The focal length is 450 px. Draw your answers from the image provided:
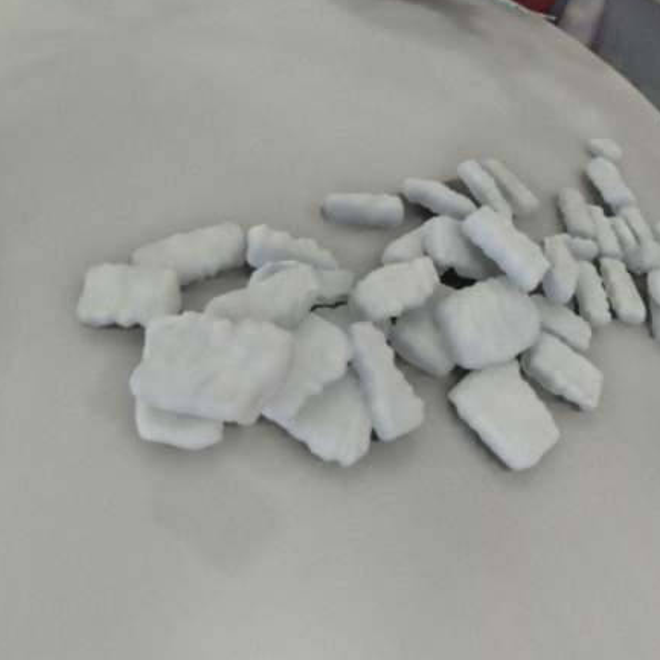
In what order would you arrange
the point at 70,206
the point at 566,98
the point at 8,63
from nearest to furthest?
the point at 70,206, the point at 8,63, the point at 566,98

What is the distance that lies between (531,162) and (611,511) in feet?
0.495

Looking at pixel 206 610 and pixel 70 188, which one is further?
pixel 70 188

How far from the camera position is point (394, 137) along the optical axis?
17.0 centimetres

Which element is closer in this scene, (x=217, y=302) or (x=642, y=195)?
(x=217, y=302)

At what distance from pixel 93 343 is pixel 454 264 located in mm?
96

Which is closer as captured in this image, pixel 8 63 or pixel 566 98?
pixel 8 63

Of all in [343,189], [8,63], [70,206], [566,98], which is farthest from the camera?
[566,98]

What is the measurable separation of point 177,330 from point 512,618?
0.321 ft

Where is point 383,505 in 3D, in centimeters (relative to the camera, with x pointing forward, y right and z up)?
(9.5, 1.2, -3.9)

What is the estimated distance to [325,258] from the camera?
116 mm

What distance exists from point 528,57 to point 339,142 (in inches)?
9.30

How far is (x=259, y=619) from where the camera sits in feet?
0.252

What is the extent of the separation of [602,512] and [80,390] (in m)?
0.141

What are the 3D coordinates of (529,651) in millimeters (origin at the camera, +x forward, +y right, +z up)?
(81, 50, -74)

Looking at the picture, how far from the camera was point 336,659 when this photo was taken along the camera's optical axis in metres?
0.075

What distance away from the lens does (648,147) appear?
25.3 centimetres

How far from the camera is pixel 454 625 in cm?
8.3

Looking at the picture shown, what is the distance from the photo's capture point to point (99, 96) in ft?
0.515

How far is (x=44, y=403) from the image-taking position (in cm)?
9.0

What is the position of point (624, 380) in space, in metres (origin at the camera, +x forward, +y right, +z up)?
(0.130, 0.099, -0.014)

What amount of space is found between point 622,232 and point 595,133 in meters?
0.114

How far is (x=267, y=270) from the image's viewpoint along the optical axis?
101 millimetres
